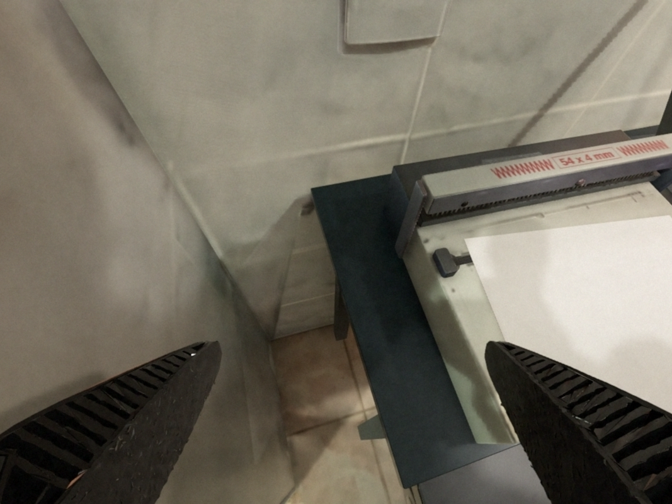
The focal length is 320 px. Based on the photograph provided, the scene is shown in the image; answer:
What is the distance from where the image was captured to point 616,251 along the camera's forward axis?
0.358m

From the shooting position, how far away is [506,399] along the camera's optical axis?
0.097 m

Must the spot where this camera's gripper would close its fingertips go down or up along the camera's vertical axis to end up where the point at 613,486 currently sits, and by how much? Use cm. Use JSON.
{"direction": "down", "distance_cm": 1.7}

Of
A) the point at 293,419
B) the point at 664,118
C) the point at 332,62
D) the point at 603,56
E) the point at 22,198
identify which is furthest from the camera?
the point at 293,419

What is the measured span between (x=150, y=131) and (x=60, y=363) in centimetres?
29.3

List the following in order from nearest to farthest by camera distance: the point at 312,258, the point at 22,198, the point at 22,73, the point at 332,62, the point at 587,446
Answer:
the point at 587,446
the point at 22,198
the point at 22,73
the point at 332,62
the point at 312,258

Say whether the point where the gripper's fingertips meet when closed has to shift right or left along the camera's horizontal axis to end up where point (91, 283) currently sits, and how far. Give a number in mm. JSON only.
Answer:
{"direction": "left", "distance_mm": 174}

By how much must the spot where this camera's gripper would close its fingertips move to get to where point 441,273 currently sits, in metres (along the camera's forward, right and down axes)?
(0.207, 0.106, -0.005)

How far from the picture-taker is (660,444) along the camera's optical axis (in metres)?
0.063

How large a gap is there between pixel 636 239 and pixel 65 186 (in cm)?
56.2

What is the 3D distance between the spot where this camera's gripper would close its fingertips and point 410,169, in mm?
310

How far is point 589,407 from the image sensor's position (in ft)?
0.239

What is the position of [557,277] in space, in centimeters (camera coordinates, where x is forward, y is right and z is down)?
(34.0, 24.4, 2.8)

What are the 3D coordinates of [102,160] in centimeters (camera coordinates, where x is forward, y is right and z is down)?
(28.1, -19.6, -7.7)

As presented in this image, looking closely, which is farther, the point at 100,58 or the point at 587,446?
the point at 100,58

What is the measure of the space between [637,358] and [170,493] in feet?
1.434

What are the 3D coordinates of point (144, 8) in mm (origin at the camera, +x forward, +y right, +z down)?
(290, -167, -213)

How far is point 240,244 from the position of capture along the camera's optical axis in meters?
0.620

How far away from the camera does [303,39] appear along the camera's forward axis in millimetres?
341

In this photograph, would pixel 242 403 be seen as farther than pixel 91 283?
Yes

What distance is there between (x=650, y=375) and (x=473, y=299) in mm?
174

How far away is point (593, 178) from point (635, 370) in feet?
0.662

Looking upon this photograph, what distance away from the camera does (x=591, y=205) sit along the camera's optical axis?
15.50 inches

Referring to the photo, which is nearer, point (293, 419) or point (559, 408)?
point (559, 408)

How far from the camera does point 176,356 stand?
101 millimetres

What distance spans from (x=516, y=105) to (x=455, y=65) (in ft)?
0.513

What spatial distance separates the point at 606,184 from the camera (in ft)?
1.287
